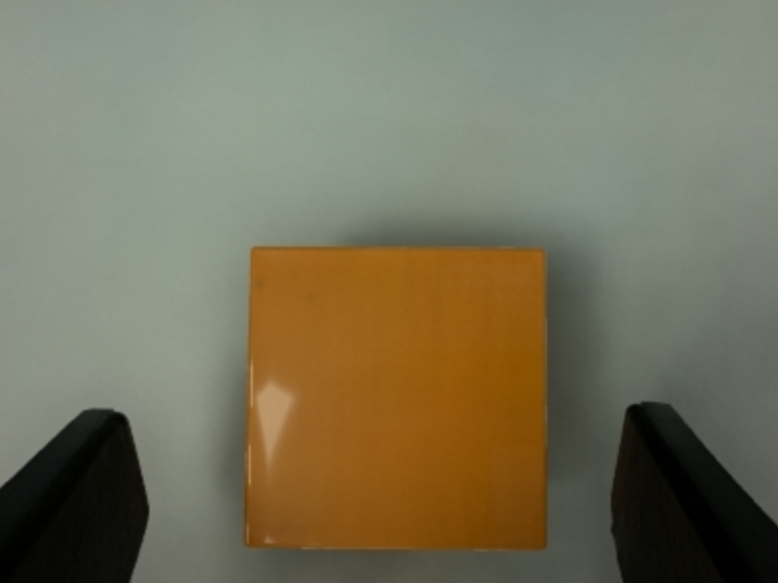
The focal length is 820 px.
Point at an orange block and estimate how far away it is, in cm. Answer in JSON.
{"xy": [450, 359], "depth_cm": 10.8}
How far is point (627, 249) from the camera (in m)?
0.148
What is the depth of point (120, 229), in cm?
14.9
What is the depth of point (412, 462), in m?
0.107
